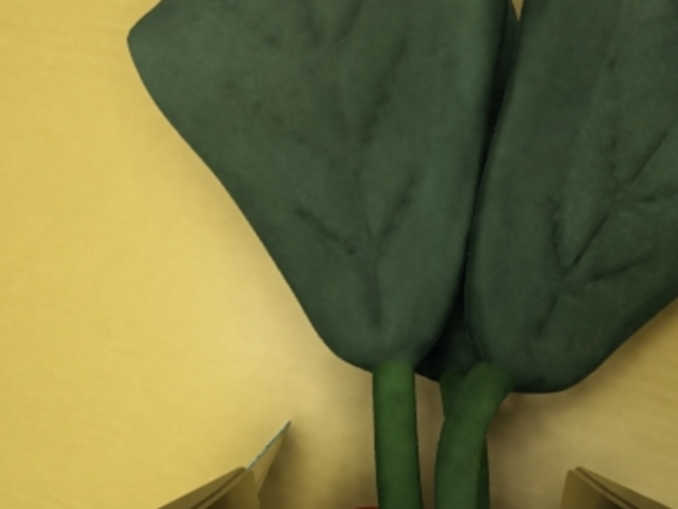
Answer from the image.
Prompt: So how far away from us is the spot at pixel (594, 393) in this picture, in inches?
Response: Around 5.5 inches.

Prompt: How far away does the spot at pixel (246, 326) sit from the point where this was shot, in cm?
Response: Estimated at 16.2 centimeters.

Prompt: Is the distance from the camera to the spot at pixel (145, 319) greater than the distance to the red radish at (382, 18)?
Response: yes

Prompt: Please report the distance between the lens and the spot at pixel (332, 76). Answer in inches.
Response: It's roughly 4.6 inches from the lens.

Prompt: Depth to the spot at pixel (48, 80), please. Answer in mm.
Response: The spot at pixel (48, 80) sits about 168 millimeters away.

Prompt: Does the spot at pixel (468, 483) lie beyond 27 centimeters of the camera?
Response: no

